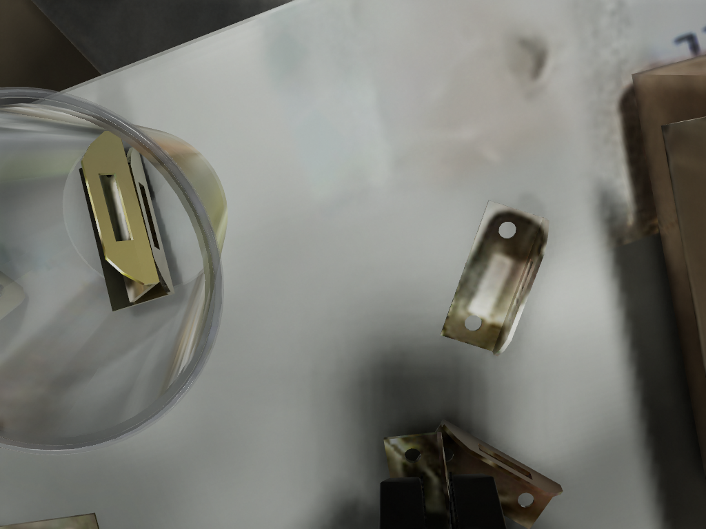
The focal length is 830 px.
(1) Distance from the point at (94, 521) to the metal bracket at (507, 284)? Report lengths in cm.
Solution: 14.1 cm
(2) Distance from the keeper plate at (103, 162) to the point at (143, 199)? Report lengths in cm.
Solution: 1.6 cm
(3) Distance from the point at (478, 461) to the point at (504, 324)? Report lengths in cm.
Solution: 4.2 cm
